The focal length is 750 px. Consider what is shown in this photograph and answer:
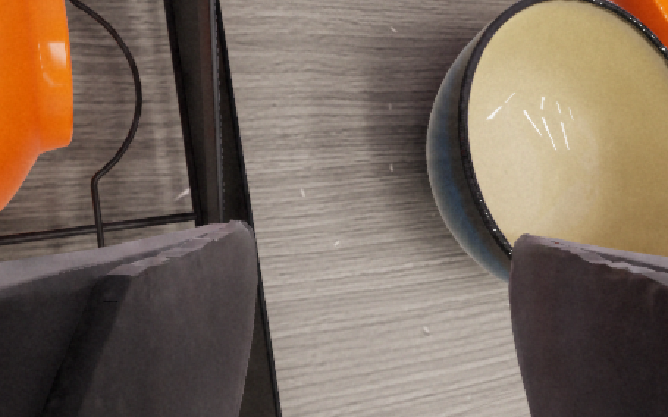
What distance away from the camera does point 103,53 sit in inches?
10.94

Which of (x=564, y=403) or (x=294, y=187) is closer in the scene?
(x=564, y=403)

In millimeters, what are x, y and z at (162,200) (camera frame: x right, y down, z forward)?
(-64, -3, 279)

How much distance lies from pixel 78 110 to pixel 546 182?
20.3 centimetres

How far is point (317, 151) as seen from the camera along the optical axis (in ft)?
1.01

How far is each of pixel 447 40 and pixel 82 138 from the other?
6.62 inches

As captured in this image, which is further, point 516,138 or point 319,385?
point 516,138

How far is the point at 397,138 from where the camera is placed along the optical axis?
324 mm

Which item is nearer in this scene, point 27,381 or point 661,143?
point 27,381

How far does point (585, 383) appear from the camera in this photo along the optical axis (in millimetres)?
79

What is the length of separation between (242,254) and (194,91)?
0.530 feet

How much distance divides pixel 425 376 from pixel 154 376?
0.856 feet

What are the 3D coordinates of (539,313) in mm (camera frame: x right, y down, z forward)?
(27, 14, 96)

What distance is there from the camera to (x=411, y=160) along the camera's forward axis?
0.33m

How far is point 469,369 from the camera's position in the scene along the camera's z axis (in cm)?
32.1

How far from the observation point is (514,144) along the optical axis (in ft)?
1.10

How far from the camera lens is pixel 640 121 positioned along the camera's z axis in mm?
325

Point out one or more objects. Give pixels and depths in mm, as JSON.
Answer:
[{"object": "bowl", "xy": [538, 100], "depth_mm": 337}]
